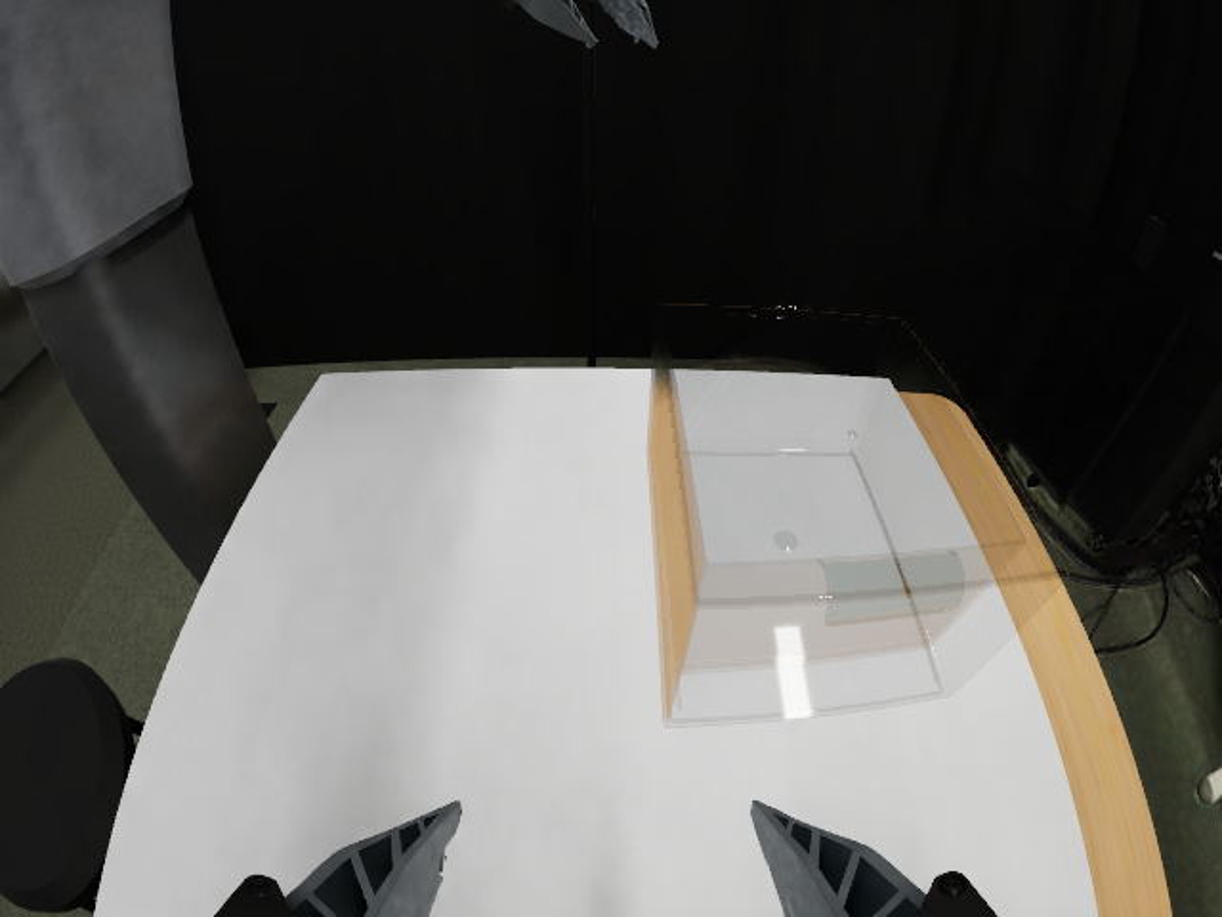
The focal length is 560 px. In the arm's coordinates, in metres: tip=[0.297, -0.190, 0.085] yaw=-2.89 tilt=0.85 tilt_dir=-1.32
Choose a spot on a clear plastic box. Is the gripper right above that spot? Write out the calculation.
Clear plastic box: at (762, 455)
Spot straight below the gripper: (606, 853)
Offset right in the image ≈ 0.059 m
Offset up in the image ≈ 0.125 m
Image right, in the arm's axes = (cos(yaw), sin(yaw)) = (cos(-2.89), sin(-2.89)) = (-0.969, -0.249)
Image up, in the arm's axes = (-sin(yaw), cos(yaw)) = (0.249, -0.969)
Move = offset right × image right + offset up × image up = 0.059 × (-0.969, -0.249) + 0.125 × (0.249, -0.969) = (-0.026, -0.136) m
New position = tip + move = (0.297, -0.190) + (-0.026, -0.136) = (0.271, -0.326) m
Distance to move = √((-0.026)² + (-0.136)²) = 0.138 m
Lined up (within 0.02 m)? 0.138 ≥ 0.02, so no
